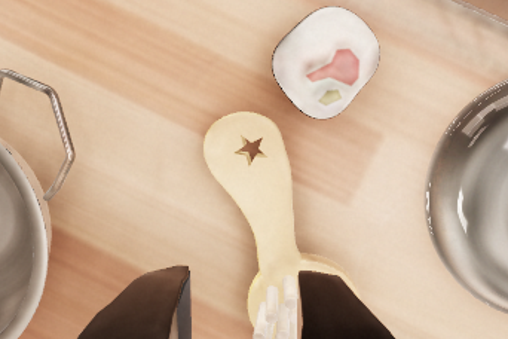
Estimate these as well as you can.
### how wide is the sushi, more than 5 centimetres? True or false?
false

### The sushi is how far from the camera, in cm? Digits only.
13.4

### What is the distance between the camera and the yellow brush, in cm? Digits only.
15.3

